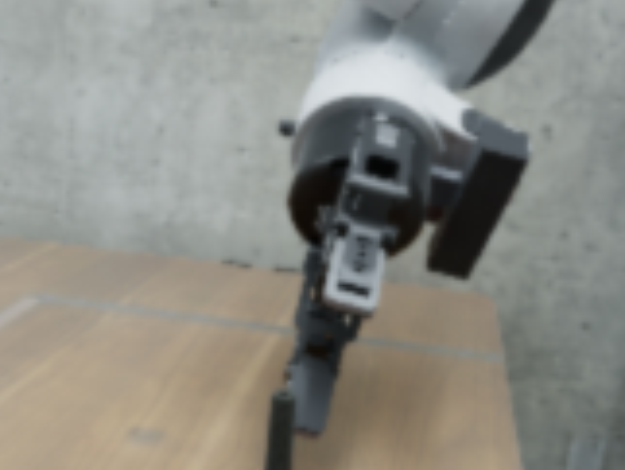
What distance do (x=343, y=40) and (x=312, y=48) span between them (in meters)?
0.493

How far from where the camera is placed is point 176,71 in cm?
105.4

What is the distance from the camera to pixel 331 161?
1.489 ft

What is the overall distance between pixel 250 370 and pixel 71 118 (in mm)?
505

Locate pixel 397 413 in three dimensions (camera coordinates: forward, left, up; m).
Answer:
(0.685, -0.066, -0.144)

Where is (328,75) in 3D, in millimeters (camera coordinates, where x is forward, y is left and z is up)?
(507, -7, 91)

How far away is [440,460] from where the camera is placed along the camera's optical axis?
61.3 centimetres

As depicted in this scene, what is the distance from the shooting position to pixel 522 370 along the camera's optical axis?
106.5 centimetres

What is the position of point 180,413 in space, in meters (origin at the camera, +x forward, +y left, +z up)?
(0.644, 0.103, -0.138)

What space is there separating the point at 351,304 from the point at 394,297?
0.662 metres

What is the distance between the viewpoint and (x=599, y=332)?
3.416 feet

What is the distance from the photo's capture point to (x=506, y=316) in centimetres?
105.4

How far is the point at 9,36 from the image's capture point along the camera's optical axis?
1077mm

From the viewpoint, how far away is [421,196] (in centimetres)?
45.4

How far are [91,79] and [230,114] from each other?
0.185 m

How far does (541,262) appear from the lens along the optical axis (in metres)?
1.035
